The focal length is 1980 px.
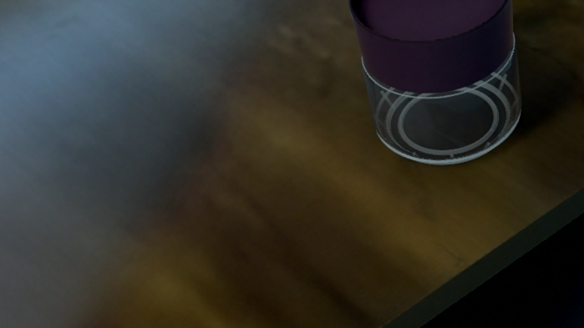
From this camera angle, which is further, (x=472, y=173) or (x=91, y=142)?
(x=91, y=142)

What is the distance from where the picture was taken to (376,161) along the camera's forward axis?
118.4 centimetres

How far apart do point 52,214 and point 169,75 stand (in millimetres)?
136

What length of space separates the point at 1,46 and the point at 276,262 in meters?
0.301

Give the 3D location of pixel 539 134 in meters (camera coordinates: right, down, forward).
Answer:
(0.147, -0.017, 1.178)

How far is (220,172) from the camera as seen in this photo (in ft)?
3.934

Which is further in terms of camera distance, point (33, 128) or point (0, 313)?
point (33, 128)

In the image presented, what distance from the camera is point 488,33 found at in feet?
3.634

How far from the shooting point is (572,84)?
1.206 m

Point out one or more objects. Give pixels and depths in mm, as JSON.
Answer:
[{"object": "purple lid", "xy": [406, 25], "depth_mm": 1130}, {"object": "clear jar", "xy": [449, 118], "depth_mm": 1137}]

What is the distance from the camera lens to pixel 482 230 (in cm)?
112.6

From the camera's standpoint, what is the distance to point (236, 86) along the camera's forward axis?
1257mm

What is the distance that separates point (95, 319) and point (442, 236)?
0.666 feet

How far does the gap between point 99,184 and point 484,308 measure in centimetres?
73.2

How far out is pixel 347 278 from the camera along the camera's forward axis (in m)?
1.116

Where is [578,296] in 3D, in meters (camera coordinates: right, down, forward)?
(0.301, 0.139, 2.081)

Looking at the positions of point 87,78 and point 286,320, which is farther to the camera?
point 87,78

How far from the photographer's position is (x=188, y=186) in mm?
1194
